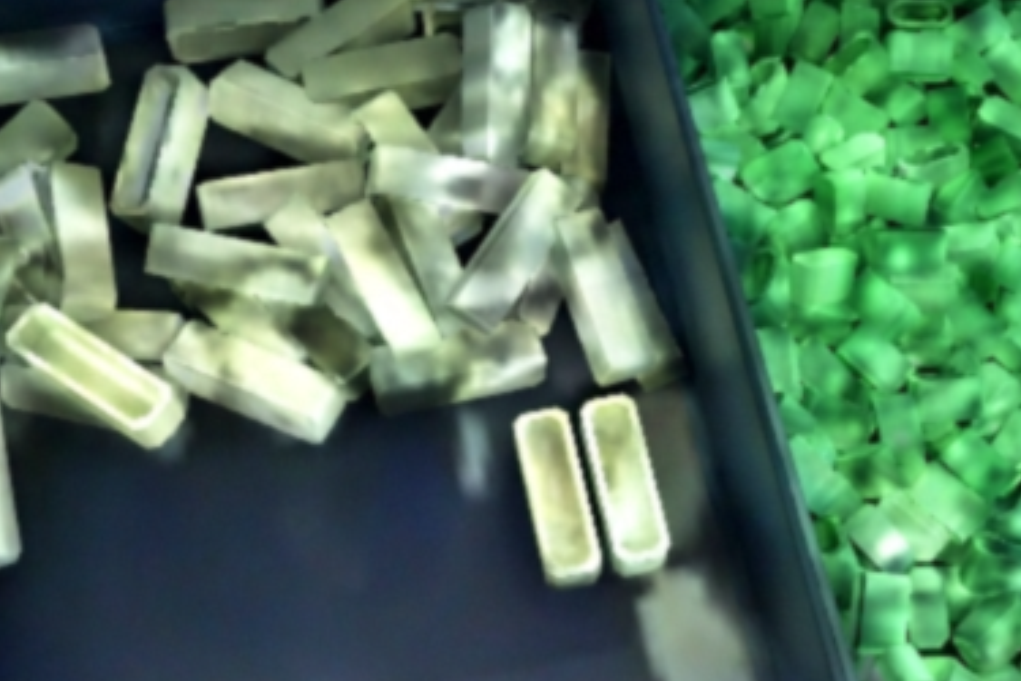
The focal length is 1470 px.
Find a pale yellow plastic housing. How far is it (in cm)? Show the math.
Pixel: (619, 429)
Edges: (602, 397), (645, 571)
Span in pixels = √((645 - 602)² + (571 - 397)²) = 179 px
True span ≈ 3.7 cm
Distance from the camera = focal length · true span / span in pixels = 1470 · 3.7 / 179 = 30.4 cm
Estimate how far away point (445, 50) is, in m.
0.327
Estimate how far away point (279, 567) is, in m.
0.298
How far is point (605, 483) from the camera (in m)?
0.295
